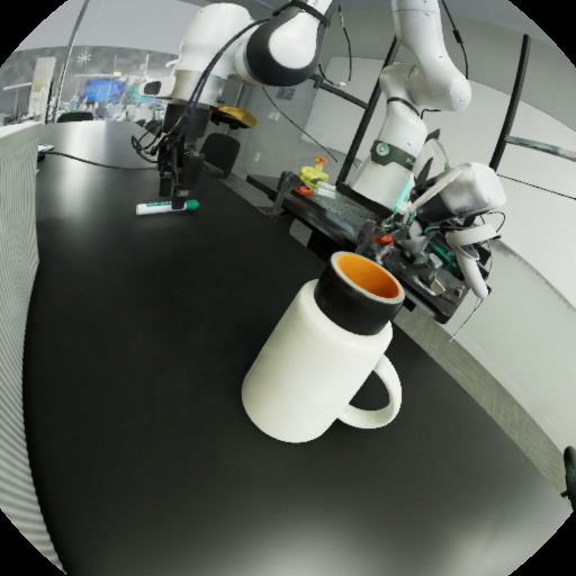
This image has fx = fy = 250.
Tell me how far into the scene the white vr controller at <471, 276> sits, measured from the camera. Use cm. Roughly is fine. 34
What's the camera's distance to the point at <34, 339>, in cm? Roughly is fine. 13
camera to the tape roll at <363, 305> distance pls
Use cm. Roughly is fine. 11
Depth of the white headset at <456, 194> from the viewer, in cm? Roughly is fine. 32
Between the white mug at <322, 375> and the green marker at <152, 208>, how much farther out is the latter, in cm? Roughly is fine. 23
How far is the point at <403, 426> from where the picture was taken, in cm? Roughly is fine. 20
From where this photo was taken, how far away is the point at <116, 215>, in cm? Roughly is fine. 33
